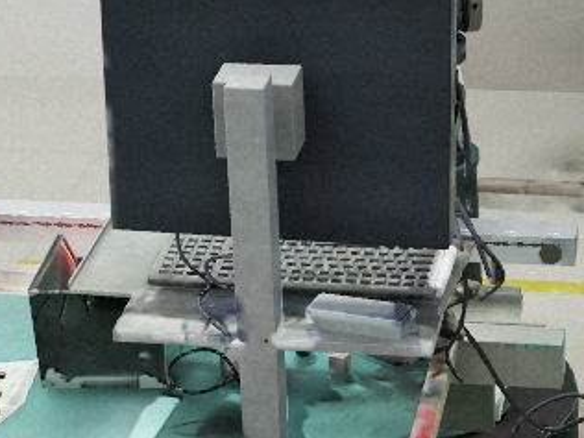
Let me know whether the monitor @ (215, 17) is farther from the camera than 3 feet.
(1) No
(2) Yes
2
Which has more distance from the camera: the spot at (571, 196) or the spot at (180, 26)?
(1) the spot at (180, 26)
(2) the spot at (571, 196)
2
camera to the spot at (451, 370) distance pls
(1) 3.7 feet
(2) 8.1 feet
2
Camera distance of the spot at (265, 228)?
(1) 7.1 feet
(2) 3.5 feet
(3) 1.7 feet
1
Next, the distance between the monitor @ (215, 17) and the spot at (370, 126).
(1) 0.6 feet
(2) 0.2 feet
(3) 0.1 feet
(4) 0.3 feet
1
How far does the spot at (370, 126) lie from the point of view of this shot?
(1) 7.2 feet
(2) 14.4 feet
1
